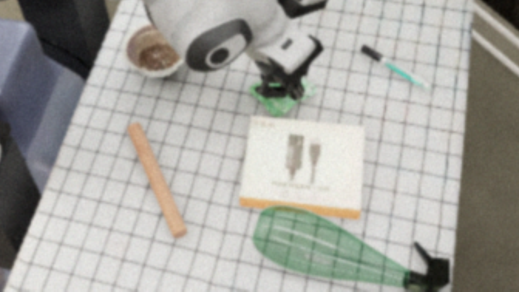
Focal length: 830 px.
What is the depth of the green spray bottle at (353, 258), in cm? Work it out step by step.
True size ≈ 25.1 cm
Edge pixels: (254, 225), (409, 277)
Apparent size = √((409 - 254)² + (277 - 225)²) = 163 px
Distance = focal length · true size / apparent size = 830 · 25.1 / 163 = 127.8 cm
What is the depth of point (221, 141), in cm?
152.4
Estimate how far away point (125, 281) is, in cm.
138.3
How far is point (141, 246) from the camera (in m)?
1.418
